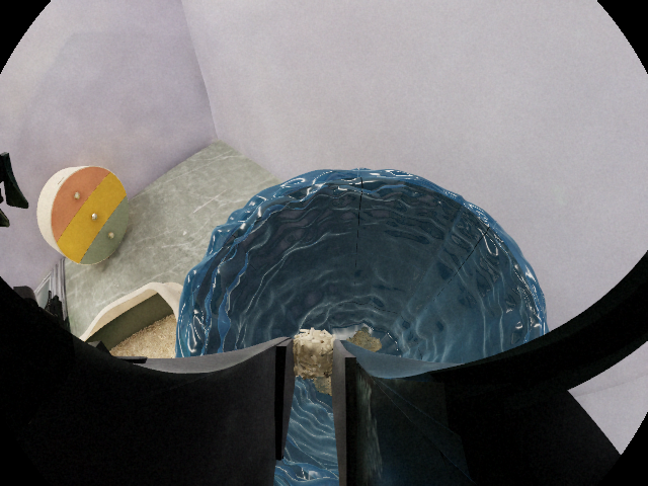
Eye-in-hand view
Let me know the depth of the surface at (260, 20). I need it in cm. Depth: 29.2 cm.
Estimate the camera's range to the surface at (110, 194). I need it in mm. It's roughly 474 mm from the lens.
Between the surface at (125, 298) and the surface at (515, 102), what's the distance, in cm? Somewhere around 56.4 cm.
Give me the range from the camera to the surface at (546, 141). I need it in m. The camera is 0.148 m from the surface at (546, 141).
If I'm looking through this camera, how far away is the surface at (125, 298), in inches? About 12.5 in.
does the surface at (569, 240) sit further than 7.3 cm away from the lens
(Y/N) Y
